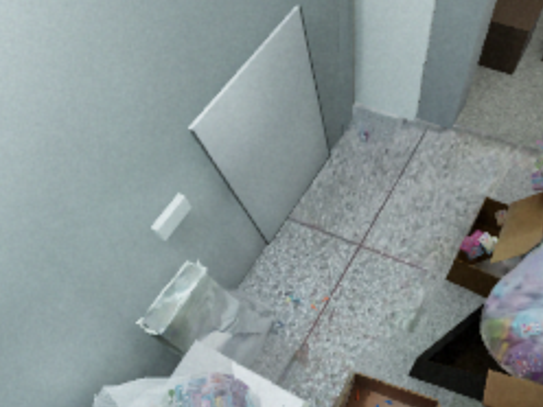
What's the range from the camera to the whitish-grey sack located at (185, 318)? Report lengths in m. Answer in JSON.
Answer: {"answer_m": 1.86}
I'd like to know the distance between the whitish-grey sack located at (185, 318) and the spot at (292, 230). Report lengths in m. Answer in JSON.
Answer: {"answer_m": 1.24}
Estimate how far from the lens the spot at (285, 103) is. Report lengths in m. Answer in JSON.
Answer: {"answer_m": 2.43}
What's the distance to the spot at (14, 357) from the camera position? Report lengths in m. Answer in JSON.
Answer: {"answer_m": 1.50}
